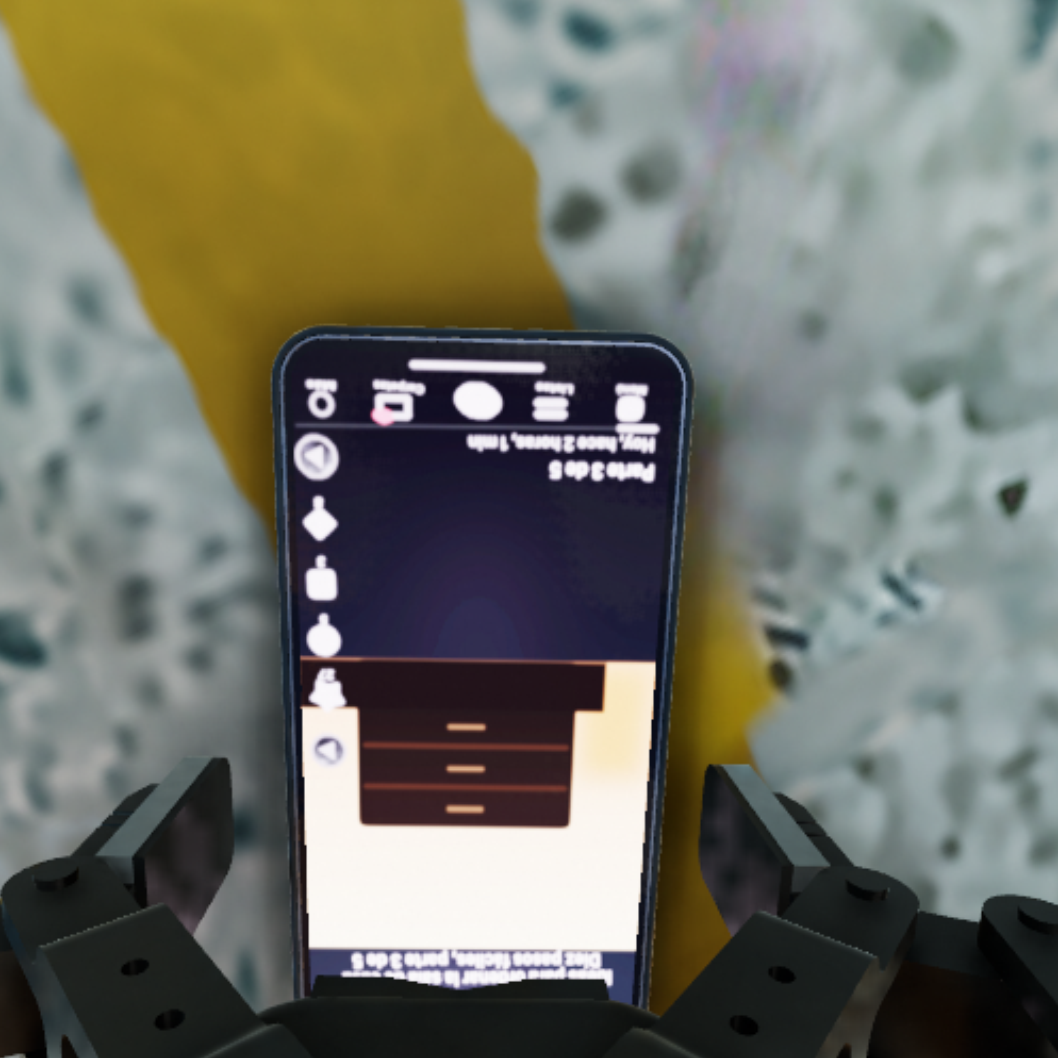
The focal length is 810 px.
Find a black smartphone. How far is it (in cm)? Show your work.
Position in the image: (422, 546)
Edge pixels: (281, 660), (674, 672)
Size in the image = sqrt((674 - 281)^2 + (672 - 660)^2) = 393 px
Actual size ≈ 7.6 cm
Distance from the camera = focal length * actual size / size in the image = 810 * 7.6 / 393 = 15.7 cm
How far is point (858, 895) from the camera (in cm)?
9.9
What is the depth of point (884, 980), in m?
0.087
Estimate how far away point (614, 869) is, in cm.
16.5
